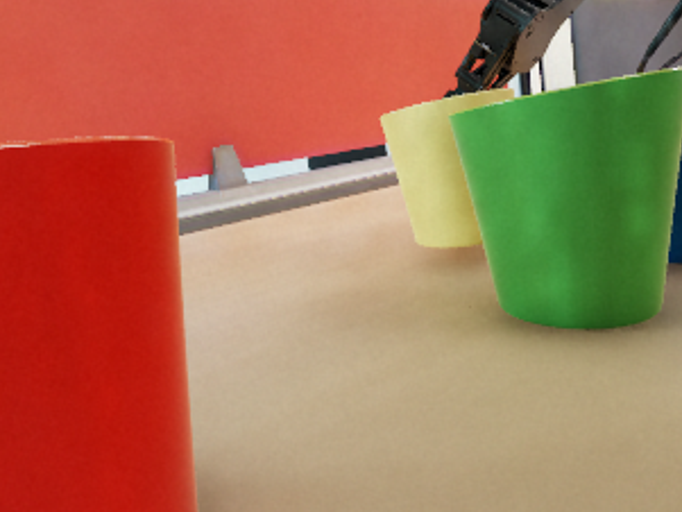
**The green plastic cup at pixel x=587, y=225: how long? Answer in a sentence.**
I'd say 0.082 m.

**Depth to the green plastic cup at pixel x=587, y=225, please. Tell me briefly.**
Roughly 0.139 m from the viewpoint.

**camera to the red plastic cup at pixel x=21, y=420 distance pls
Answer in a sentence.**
I'd say 0.056 m.

